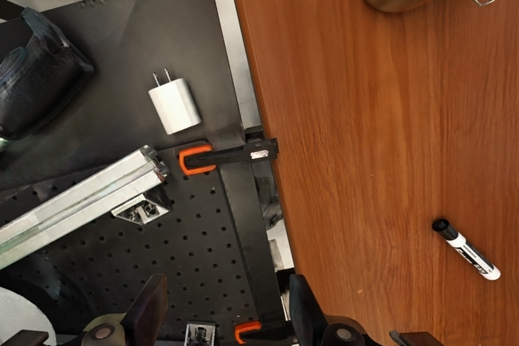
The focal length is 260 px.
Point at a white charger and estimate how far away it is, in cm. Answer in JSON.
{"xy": [178, 115], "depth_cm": 26.7}
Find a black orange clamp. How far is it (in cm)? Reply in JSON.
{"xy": [262, 147], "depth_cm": 25.9}
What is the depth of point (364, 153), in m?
0.29
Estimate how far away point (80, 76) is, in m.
0.25
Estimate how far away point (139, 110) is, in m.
0.29
